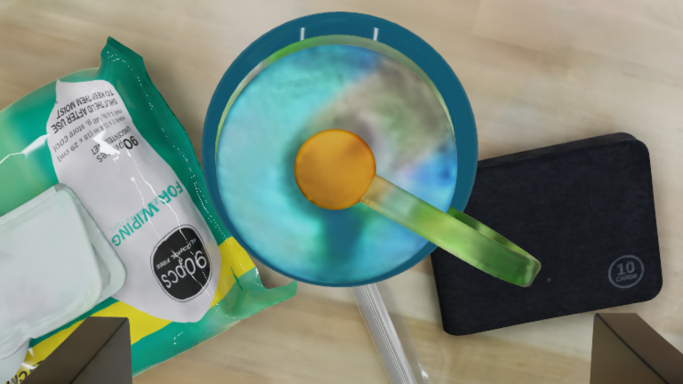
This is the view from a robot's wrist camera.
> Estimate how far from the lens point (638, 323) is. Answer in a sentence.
The distance between the lens and point (638, 323) is 14 cm.
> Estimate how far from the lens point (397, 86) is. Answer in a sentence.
The distance between the lens and point (397, 86) is 22 cm.
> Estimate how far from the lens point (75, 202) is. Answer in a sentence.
The distance between the lens and point (75, 202) is 38 cm.
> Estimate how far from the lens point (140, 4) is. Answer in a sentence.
The distance between the lens and point (140, 4) is 42 cm.
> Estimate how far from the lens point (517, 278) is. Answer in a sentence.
The distance between the lens and point (517, 278) is 23 cm.
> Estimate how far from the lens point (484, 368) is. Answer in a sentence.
The distance between the lens and point (484, 368) is 45 cm.
